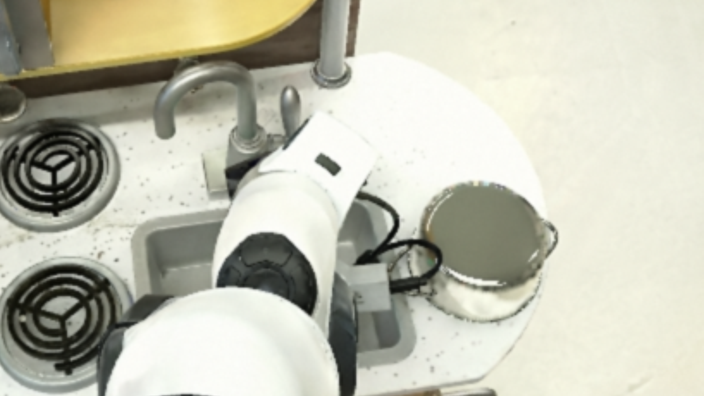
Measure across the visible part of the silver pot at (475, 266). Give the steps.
Actual size: about 13.4 cm
Opposite edges: (449, 316), (509, 188)
Apparent size = sqrt((509 - 449)^2 + (316 - 188)^2) = 141 px
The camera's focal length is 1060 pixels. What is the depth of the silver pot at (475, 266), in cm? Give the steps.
Distance = focal length * actual size / apparent size = 1060 * 13.4 / 141 = 100.7 cm
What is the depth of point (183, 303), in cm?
48.8
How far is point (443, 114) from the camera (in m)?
1.143
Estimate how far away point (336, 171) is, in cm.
82.6
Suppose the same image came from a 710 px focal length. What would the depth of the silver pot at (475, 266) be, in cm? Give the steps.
Distance = focal length * actual size / apparent size = 710 * 13.4 / 141 = 67.5 cm
